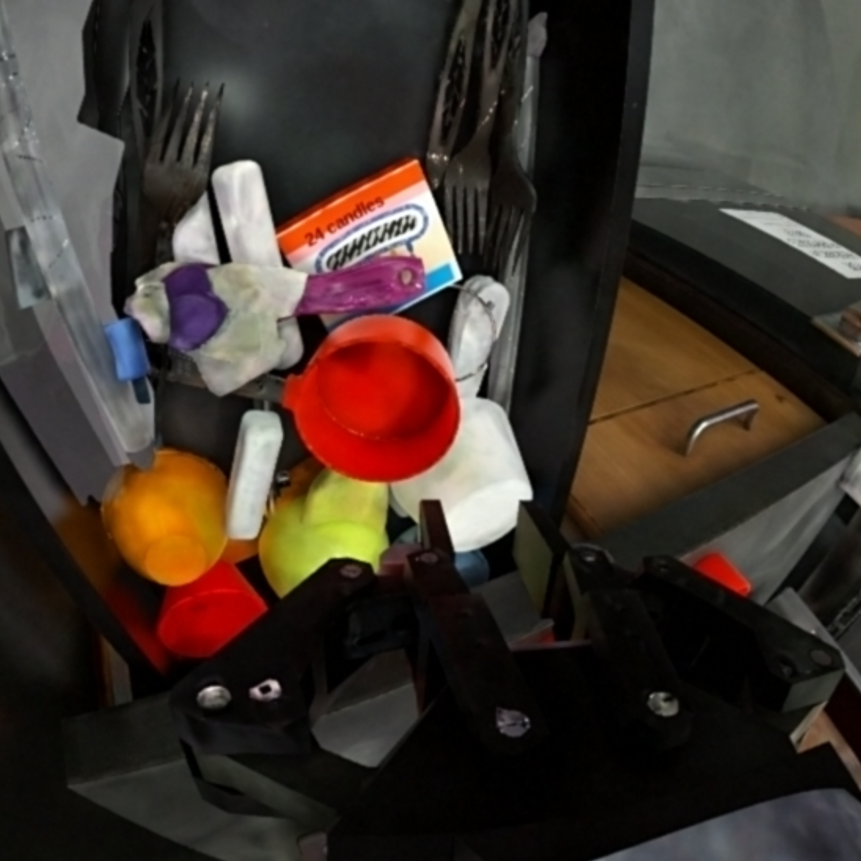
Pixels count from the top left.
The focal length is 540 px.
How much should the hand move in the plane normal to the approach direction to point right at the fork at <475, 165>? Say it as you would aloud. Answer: Right by one centimetre, up by fourteen centimetres.
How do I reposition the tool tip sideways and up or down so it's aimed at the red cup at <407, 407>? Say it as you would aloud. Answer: Left by two centimetres, up by one centimetre.
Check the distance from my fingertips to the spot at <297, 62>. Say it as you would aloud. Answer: Nineteen centimetres.
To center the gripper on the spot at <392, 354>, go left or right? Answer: Left.
